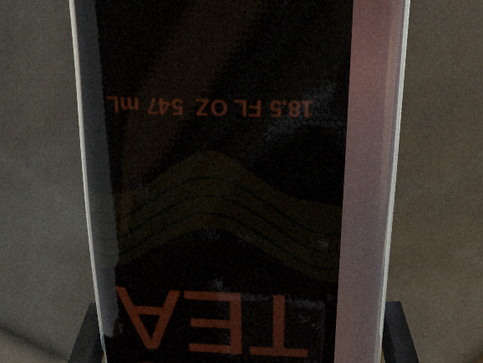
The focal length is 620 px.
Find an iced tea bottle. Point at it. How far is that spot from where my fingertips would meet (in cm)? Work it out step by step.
Where the fingertips would meet: pixel (245, 318), depth ≈ 16.2 cm
Iced tea bottle: pixel (206, 358), depth ≈ 12.7 cm
Forward = object depth - fingertip depth = 12.7 - 16.2 = -3.5 cm
Right of the fingertips ≈ -0.7 cm
Down from the fingertips ≈ 0.0 cm
Distance = √(forward² + right² + down²) = √((-3.5)² + (-0.7)² + 0.0²) = 3.6 cm
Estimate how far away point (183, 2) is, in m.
0.103
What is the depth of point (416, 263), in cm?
24.5
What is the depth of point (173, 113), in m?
0.110
